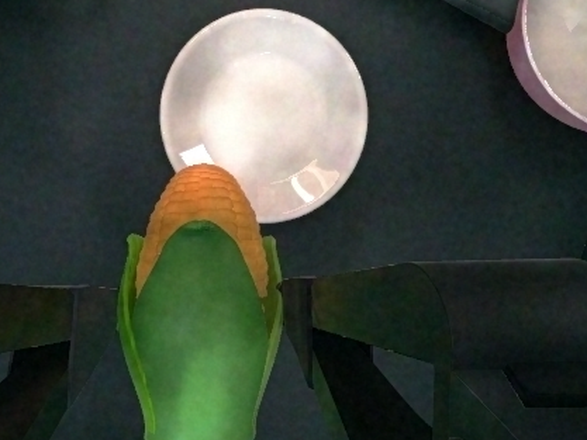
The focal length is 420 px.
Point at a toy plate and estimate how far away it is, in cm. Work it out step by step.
Location: (252, 123)
Opposite edges: (177, 55), (355, 165)
Size in the image = √((355 − 177)² + (165 − 55)²) = 209 px
Actual size ≈ 9.8 cm
Distance = focal length × actual size / size in the image = 420 × 9.8 / 209 = 19.7 cm
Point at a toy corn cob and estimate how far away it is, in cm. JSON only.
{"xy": [203, 326], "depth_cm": 9.6}
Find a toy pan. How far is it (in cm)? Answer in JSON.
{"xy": [556, 7], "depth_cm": 21.7}
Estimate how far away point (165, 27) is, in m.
0.20
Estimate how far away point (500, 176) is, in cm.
22.7
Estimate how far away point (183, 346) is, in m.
0.10
